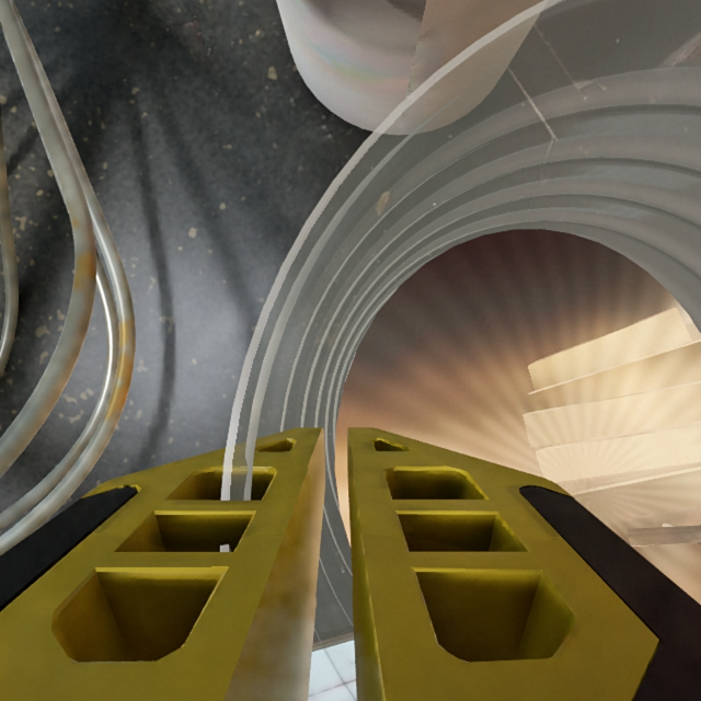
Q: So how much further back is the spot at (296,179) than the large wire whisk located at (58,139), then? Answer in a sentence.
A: Compared with the large wire whisk located at (58,139), the spot at (296,179) is farther from the lens by 10.0 cm.
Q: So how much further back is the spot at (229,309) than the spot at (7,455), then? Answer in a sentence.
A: Compared with the spot at (7,455), the spot at (229,309) is farther from the lens by 14.0 cm.
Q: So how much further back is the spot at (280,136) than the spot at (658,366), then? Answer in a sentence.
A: Compared with the spot at (658,366), the spot at (280,136) is farther from the lens by 11.7 cm.
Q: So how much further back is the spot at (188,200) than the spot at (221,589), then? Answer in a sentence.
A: Compared with the spot at (221,589), the spot at (188,200) is farther from the lens by 21.0 cm.
